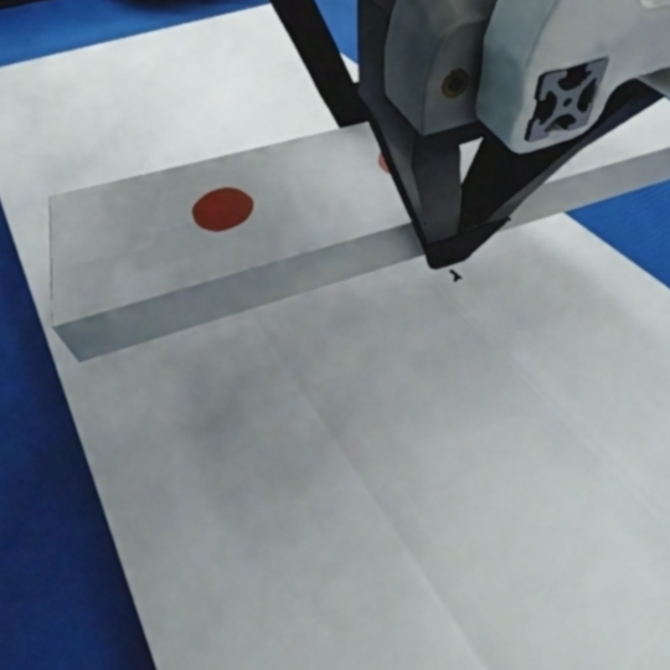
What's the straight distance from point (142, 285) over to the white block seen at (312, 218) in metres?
Roughly 0.050 metres in a straight line.
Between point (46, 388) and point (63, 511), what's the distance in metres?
roughly 0.051 metres
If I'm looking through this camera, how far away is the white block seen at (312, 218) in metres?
The white block seen at (312, 218) sits about 0.147 metres away.
